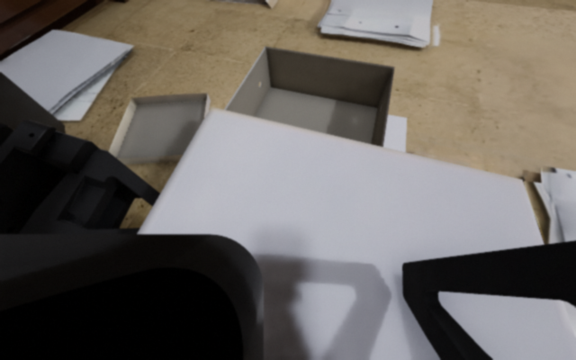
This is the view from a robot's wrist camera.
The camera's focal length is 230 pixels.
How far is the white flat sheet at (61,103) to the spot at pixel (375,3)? 1.033 m.
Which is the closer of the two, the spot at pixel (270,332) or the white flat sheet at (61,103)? The spot at pixel (270,332).
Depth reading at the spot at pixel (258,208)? 0.119 m.
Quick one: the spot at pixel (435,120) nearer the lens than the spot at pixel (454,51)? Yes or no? Yes.
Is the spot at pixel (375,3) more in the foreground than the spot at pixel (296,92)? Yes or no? No.
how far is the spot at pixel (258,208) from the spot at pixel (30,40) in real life 1.196 m.
